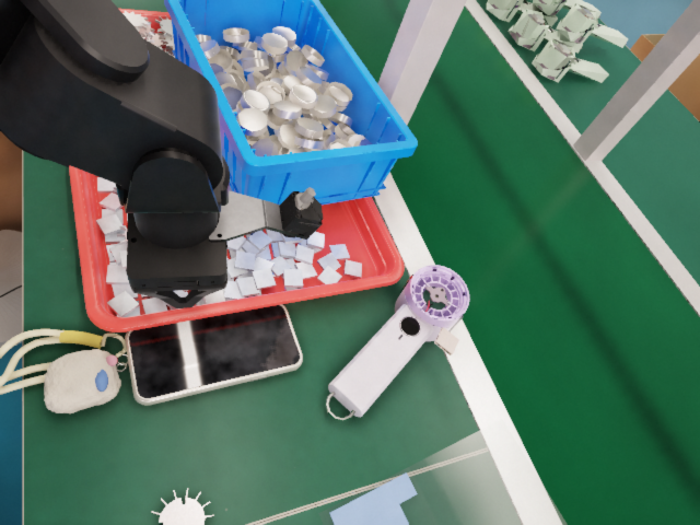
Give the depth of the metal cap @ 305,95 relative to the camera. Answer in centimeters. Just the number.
56.8
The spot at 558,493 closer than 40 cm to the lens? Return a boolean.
false
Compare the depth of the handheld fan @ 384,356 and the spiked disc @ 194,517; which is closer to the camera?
spiked disc
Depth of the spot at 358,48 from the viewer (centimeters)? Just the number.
86.8
